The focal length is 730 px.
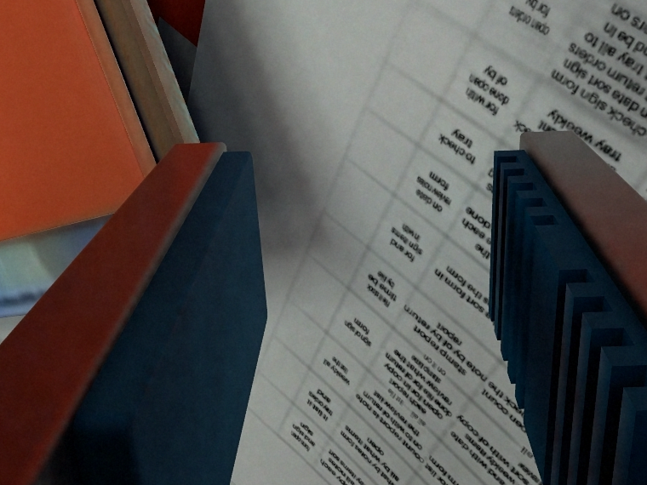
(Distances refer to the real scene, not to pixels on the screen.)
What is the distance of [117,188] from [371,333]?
7.0cm

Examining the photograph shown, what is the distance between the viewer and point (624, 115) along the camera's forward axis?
4.67 inches

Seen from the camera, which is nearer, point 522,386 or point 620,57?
point 522,386

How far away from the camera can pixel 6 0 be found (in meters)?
0.165

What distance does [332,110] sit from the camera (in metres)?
0.161

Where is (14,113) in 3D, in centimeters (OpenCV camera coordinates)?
(-7.5, -3.2, 18.1)

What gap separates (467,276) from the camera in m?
0.155

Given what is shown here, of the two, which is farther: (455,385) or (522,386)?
(455,385)

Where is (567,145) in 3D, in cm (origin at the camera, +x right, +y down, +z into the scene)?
(2.5, -1.0, 7.4)

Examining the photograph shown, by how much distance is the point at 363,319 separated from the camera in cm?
18.2

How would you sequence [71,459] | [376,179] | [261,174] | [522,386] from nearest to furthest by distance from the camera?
[71,459]
[522,386]
[376,179]
[261,174]

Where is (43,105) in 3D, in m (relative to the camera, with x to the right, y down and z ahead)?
(-0.065, -0.032, 0.172)

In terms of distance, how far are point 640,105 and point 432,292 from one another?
64 millimetres

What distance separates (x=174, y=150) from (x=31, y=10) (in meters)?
0.103

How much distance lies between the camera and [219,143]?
0.081 m

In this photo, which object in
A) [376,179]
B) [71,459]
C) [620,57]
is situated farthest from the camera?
[376,179]

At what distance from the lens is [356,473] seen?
0.678 ft

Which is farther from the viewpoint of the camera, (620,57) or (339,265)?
(339,265)

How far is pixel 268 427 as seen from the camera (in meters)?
0.225

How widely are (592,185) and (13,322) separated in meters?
0.268

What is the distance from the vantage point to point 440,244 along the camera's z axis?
0.156 meters

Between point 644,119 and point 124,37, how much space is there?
0.342 ft

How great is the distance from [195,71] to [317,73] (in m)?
0.042
